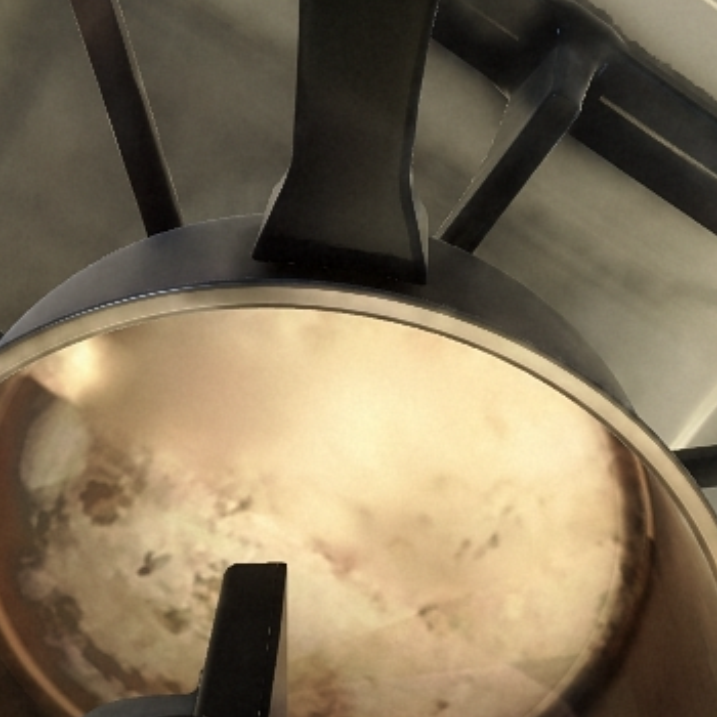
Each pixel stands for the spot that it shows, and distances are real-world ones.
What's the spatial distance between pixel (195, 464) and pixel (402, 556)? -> around 47 mm
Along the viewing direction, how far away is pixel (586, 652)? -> around 289 mm
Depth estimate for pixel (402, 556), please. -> around 280 mm
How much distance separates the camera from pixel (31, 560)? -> around 281 mm
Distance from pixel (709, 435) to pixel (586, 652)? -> around 73 mm
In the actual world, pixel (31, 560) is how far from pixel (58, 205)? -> around 84 mm
